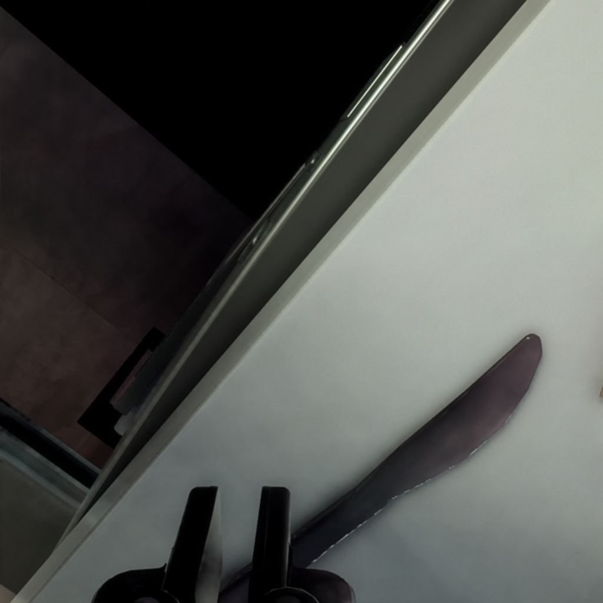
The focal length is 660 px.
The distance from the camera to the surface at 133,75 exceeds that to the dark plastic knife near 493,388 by 0.801m.
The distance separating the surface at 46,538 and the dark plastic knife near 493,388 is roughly 0.242m.
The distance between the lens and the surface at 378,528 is 0.202m.
